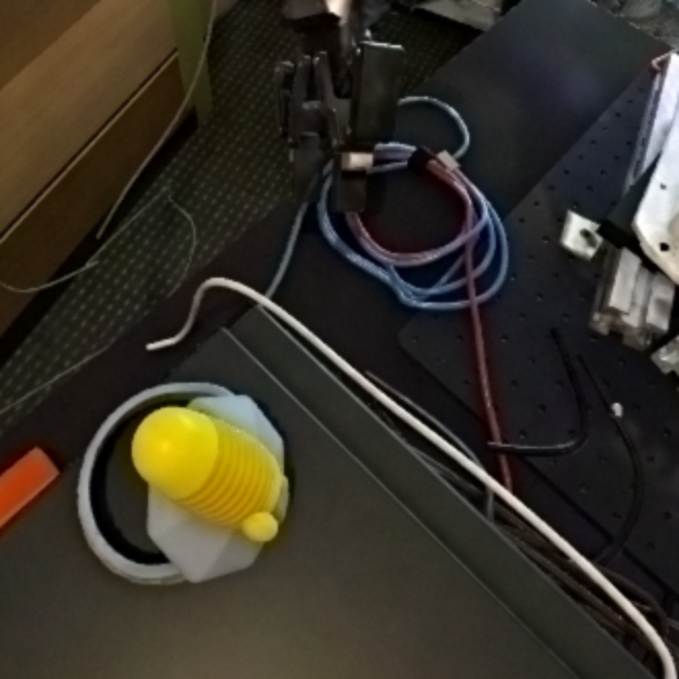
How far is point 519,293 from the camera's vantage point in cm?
54.5

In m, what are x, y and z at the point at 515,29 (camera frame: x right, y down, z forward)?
(0.203, -0.358, 0.671)

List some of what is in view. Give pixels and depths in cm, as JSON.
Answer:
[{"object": "yellow handled ring", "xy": [229, 457], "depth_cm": 25.6}]

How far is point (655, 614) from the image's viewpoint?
0.44 m

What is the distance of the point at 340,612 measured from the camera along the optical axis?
0.34 m

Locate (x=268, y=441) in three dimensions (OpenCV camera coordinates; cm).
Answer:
(-3.2, 3.8, 30.3)

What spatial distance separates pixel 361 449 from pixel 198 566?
116mm

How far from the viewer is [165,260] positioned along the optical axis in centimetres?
131.4

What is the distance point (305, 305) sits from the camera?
54.0cm

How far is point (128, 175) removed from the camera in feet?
4.09

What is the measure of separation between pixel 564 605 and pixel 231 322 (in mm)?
233

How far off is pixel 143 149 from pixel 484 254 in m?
0.92

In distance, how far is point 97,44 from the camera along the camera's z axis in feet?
3.05

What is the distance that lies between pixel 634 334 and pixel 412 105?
295 millimetres

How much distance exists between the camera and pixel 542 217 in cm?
57.2
